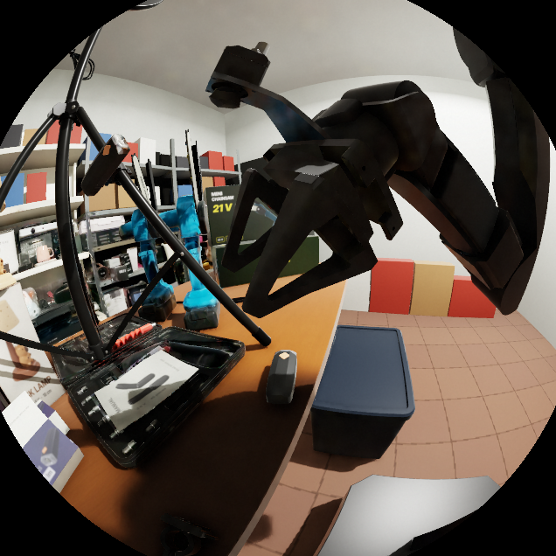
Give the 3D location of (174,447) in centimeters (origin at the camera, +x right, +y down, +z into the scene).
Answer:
(-10.4, 17.1, 14.7)

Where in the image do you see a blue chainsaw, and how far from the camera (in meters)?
(194, 213), 0.367 meters

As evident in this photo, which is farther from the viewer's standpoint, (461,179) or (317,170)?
(461,179)

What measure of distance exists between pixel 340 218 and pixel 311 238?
2.171 feet

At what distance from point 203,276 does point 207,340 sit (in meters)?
0.12

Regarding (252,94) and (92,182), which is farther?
(92,182)

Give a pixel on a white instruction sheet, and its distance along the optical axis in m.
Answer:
[164, 381], 0.222 m

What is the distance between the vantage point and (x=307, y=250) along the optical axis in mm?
743

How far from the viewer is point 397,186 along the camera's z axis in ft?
0.56

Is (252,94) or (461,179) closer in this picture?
(252,94)

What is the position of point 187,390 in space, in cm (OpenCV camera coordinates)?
(-11.4, 14.2, 22.4)

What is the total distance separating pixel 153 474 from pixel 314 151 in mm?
282

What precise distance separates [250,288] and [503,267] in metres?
0.29

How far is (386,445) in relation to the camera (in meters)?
0.61

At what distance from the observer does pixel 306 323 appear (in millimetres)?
402

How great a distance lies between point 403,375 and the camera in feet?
2.38

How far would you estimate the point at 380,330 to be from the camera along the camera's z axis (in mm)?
1105

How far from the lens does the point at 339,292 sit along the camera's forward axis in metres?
0.55

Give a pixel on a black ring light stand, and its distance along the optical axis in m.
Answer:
(78,301), 0.202 m

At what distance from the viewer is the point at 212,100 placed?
0.255ft
